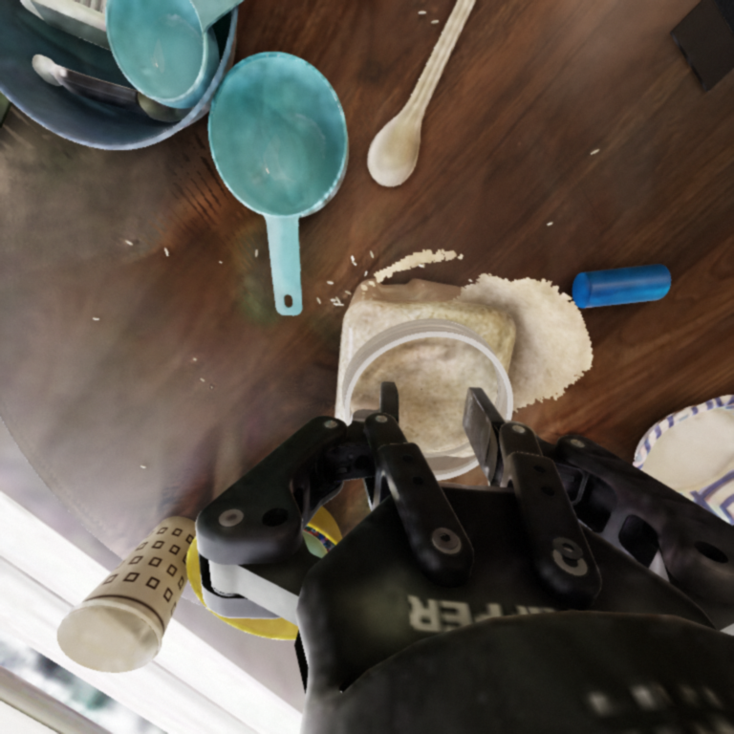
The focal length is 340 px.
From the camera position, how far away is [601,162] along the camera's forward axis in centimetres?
26.4

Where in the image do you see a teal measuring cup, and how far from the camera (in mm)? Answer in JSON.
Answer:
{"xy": [282, 157], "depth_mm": 270}

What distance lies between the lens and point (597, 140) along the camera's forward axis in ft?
0.85

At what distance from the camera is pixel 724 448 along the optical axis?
0.34 meters

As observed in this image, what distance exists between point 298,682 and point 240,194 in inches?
47.29

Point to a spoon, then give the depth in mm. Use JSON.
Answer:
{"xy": [384, 167], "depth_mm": 270}

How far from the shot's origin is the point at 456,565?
0.217 ft

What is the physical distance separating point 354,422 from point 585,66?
12.08 inches

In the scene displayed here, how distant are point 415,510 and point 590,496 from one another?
0.262 ft

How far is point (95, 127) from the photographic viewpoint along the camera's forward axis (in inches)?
9.17

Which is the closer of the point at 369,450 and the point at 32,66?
the point at 369,450

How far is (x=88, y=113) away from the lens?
0.24m

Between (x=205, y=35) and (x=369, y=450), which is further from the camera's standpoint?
(x=205, y=35)

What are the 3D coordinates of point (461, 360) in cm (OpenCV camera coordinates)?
(5.2, -0.3, 18.9)

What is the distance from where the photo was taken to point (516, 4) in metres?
0.23

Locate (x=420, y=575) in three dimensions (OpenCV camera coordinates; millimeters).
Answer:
(11, 42, 69)

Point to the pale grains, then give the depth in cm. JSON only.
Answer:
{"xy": [552, 337], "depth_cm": 17.9}

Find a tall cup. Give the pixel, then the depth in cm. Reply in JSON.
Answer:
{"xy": [139, 598], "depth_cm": 30.8}

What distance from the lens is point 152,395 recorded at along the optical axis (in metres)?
0.35

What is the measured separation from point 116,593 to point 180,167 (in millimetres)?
372

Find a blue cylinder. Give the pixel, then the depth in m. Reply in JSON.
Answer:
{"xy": [601, 294], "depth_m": 0.270}

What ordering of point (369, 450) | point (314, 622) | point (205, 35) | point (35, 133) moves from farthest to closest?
point (35, 133) > point (205, 35) > point (369, 450) > point (314, 622)
